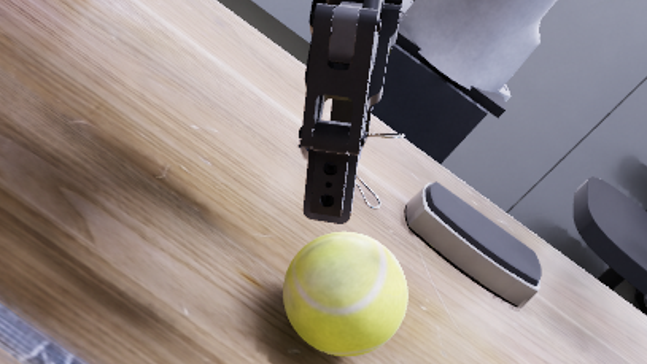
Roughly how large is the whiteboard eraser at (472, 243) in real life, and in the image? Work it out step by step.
Real size ≈ 11.5 cm
Endpoints: (410, 199), (538, 291)
Apparent size = √((538 - 410)² + (291 - 199)²) = 158 px
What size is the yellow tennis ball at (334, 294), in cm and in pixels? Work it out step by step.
Real size ≈ 6.4 cm
Endpoints: (283, 294), (408, 294)
Apparent size = 408 - 283 = 125 px
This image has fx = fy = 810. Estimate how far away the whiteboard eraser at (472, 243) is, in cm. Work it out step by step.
Depth = focal length × real size / apparent size = 810 × 11.5 / 158 = 59.0 cm
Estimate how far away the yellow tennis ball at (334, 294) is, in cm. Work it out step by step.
Depth = focal length × real size / apparent size = 810 × 6.4 / 125 = 41.5 cm
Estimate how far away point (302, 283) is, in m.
0.417
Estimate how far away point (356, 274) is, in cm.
40.7
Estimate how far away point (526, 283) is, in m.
0.602
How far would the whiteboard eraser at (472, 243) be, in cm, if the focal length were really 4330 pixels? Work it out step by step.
Depth = focal length × real size / apparent size = 4330 × 11.5 / 158 = 315.2 cm
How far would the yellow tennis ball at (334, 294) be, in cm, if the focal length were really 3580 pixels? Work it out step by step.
Depth = focal length × real size / apparent size = 3580 × 6.4 / 125 = 183.3 cm
